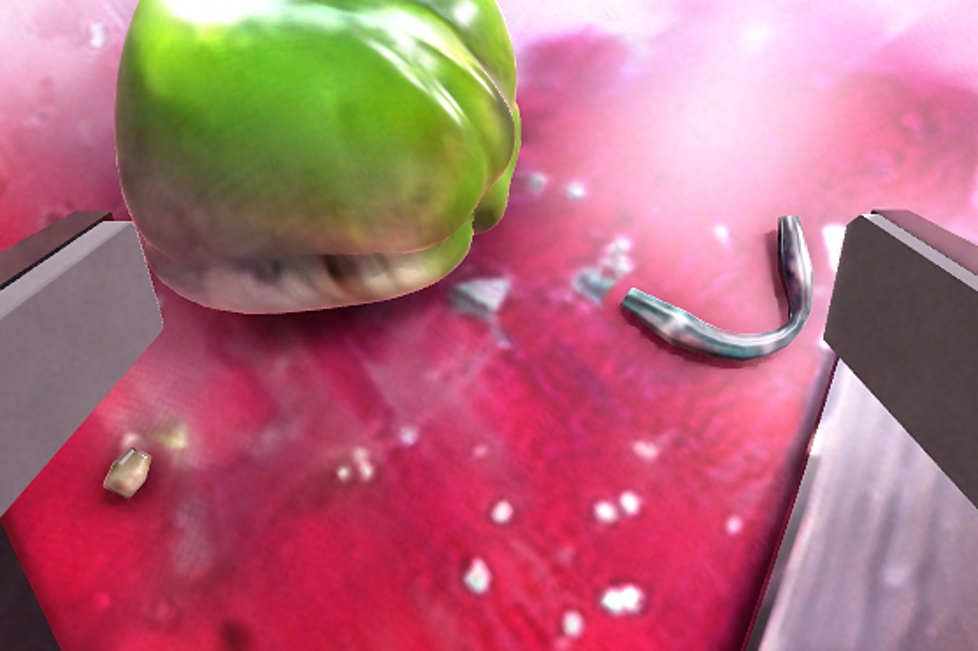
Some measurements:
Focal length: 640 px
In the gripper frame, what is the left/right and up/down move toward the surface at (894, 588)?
Right: 9.1 cm, down: 8.9 cm
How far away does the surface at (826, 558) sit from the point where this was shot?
About 14.4 cm
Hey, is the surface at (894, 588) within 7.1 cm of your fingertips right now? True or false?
False
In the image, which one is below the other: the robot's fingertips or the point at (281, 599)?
The point at (281, 599)
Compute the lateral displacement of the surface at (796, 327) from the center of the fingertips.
Right: 8.1 cm
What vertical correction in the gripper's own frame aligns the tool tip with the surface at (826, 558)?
Down: 8.5 cm
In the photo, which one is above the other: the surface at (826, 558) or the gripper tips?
The gripper tips
